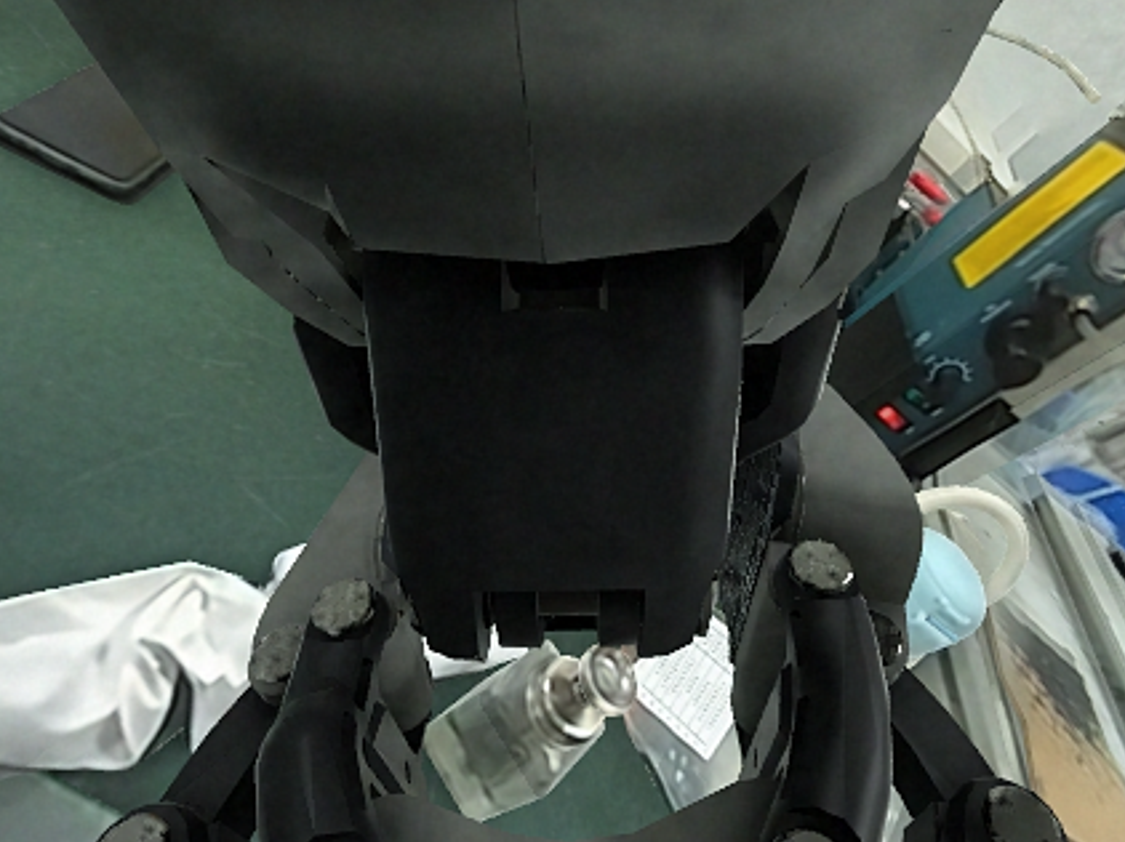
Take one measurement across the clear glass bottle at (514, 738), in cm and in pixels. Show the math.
Real size: about 5.0 cm
Endpoints: (479, 685), (549, 792)
Size in the image = sqrt((549 - 479)^2 + (792 - 685)^2) = 128 px
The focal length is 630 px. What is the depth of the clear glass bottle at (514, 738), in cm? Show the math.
Distance from the camera = focal length * real size / size in the image = 630 * 5.0 / 128 = 24.6 cm
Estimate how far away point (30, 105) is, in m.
0.367
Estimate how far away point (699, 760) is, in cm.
33.6
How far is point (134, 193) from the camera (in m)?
0.375
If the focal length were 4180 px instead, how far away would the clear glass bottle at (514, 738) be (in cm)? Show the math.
Distance from the camera = focal length * real size / size in the image = 4180 * 5.0 / 128 = 163.3 cm
